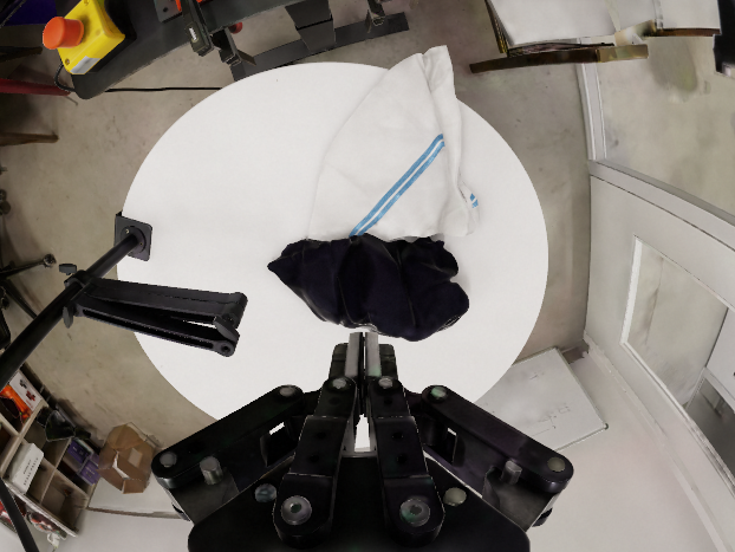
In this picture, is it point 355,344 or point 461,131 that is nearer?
point 355,344

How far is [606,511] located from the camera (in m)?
0.973

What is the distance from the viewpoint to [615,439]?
4.022ft

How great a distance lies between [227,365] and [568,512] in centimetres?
139.8

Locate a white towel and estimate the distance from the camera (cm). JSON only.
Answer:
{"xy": [372, 161], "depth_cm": 52.0}

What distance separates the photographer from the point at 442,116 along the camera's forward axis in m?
0.500

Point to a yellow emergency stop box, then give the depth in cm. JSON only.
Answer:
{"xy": [101, 12], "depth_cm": 23.4}

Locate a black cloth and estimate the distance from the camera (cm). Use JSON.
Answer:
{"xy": [392, 302], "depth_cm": 53.8}

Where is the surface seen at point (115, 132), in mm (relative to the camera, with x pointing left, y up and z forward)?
(983, 558, 1055)

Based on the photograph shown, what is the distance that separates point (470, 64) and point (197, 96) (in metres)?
0.971

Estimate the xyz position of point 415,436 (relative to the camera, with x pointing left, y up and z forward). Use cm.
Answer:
(-1.3, -4.4, 9.0)

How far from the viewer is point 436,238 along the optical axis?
611mm

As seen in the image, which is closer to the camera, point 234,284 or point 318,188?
point 318,188

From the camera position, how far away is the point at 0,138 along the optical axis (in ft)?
2.258

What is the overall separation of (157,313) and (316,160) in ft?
1.071

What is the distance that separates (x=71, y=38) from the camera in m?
0.221

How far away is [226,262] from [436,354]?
0.466 metres

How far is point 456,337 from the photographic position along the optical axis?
2.365 feet

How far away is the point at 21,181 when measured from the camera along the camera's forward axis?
3.471 ft
